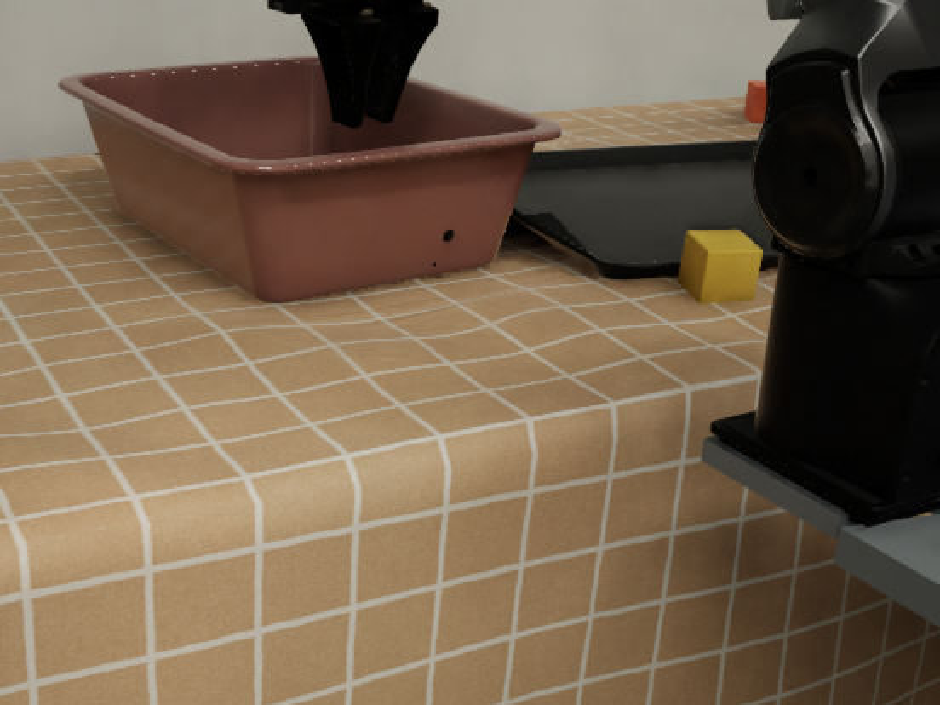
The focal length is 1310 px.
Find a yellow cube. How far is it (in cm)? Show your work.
Position in the image: (734, 275)
Edge pixels: (679, 267), (759, 267)
Apparent size = 759 - 679 = 80 px
Physical size ≈ 4.7 cm
Distance from the camera = focal length × physical size / apparent size = 1310 × 4.7 / 80 = 77.0 cm
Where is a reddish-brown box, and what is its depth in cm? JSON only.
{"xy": [220, 172], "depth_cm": 72.3}
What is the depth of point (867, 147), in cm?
47.2
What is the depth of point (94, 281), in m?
0.785
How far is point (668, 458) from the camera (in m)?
0.658
